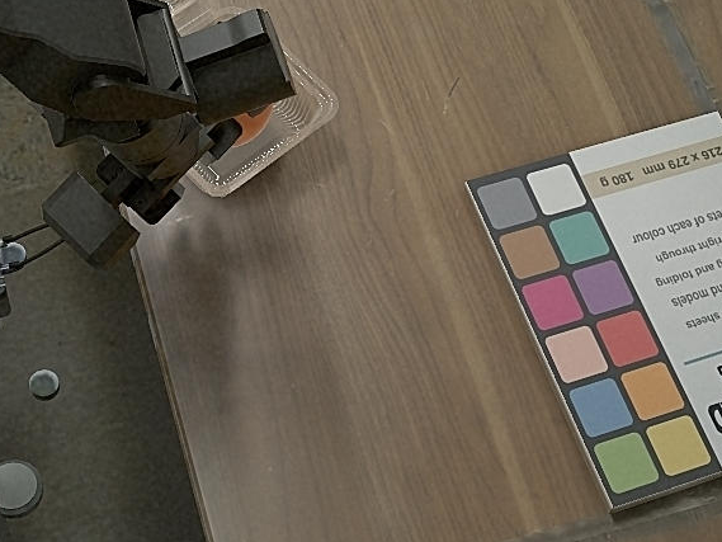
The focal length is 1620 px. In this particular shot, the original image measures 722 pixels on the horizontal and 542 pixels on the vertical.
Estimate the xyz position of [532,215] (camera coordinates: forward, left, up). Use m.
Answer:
(1.230, -0.130, 0.042)

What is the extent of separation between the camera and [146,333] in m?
2.128

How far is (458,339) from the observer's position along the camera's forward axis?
119.1cm

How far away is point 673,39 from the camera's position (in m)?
1.336

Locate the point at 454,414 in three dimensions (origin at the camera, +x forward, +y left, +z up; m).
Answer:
(1.163, -0.067, -0.103)

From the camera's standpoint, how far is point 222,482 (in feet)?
3.688

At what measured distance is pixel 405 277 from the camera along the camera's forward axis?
3.975ft

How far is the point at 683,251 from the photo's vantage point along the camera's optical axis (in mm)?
1227

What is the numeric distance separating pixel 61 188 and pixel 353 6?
1.099 feet

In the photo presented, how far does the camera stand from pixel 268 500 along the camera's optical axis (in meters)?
1.121

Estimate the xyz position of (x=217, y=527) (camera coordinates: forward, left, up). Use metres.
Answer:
(1.109, 0.098, -0.175)

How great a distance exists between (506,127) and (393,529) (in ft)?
1.137

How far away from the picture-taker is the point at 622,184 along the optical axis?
49.21 inches

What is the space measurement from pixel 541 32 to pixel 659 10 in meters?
0.105

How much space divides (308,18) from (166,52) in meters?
0.361

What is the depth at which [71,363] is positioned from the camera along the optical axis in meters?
2.099

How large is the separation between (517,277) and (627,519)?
7.71 inches
